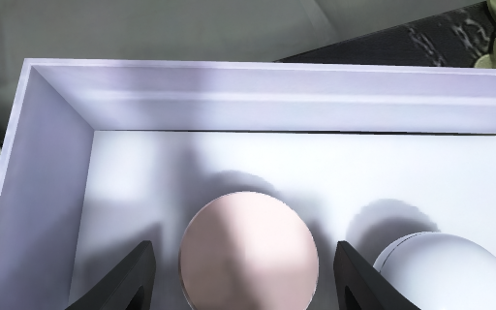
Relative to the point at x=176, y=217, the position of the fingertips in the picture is lower.
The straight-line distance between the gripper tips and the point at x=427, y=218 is 94 mm.
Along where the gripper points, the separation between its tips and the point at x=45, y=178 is 12 mm.
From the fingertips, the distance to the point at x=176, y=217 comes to 44 mm.
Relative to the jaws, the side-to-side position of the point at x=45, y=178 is 71 mm to the left.
